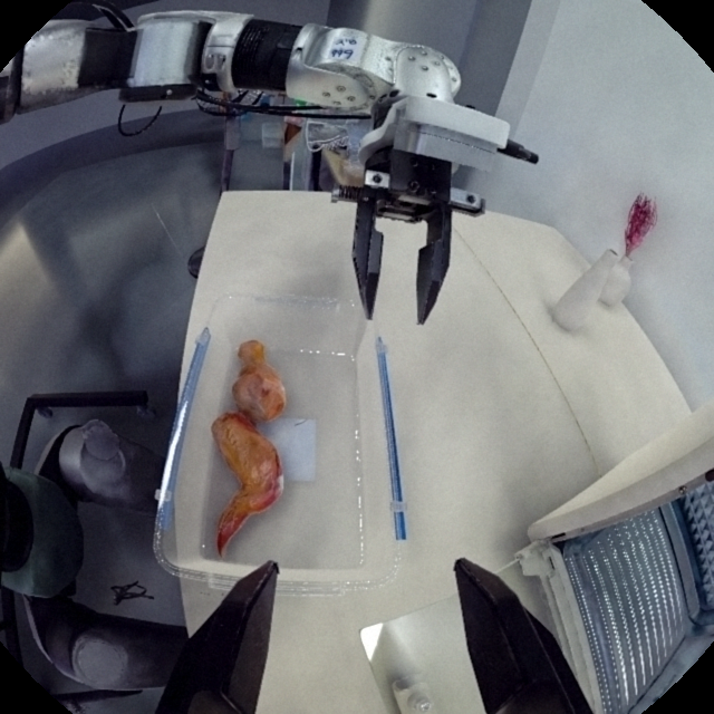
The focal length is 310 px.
Query: am i left of the slim white vase located at (580,302)
Result: yep
Query: nearest to the jaws — the spot at (157,75) or the curved orange-brown food located at (237,451)?
Result: curved orange-brown food located at (237,451)
Query: Up or down, and how much, to bring the fingers in line with the slim white vase located at (580,302) in the wrist camera picture? Answer in centimetres.
Result: 9.7 up
Query: Left or right: where is the spot at (336,185) relative to the jaws?
Result: left
